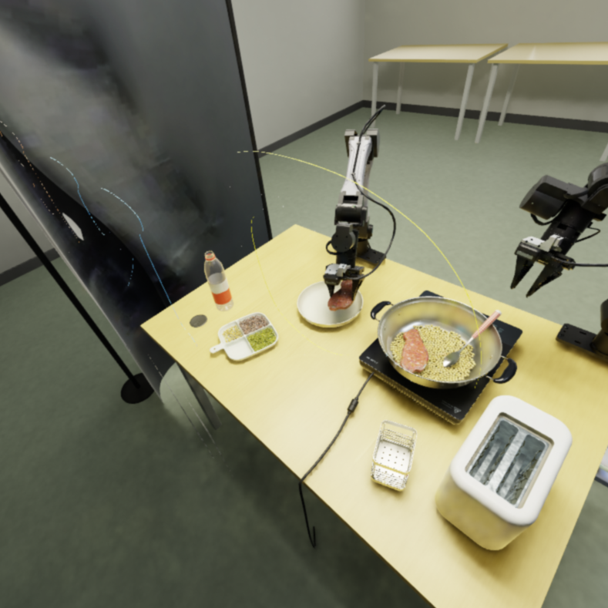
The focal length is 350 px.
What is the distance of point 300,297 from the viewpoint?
1.160 metres

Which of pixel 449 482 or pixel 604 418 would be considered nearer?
pixel 449 482

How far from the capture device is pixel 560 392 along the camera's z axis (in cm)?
87.0

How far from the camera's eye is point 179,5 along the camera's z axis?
1.137 m

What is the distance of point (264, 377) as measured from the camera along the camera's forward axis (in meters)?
0.967

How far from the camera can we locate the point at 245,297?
1228 mm

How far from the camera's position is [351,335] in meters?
1.055

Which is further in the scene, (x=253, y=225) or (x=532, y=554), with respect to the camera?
(x=253, y=225)

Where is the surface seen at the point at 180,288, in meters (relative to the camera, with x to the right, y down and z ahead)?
(-0.589, -0.069, 1.601)

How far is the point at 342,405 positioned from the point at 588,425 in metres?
0.536

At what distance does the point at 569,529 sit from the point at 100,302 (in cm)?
157.6

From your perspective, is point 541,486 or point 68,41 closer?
point 541,486

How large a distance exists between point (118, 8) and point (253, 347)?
1.087 meters

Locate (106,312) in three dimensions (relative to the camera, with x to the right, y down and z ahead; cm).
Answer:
(-84.6, 3.9, 142.0)

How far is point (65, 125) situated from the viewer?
3.429 feet

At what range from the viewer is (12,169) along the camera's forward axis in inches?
40.40

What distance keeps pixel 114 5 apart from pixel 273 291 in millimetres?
975
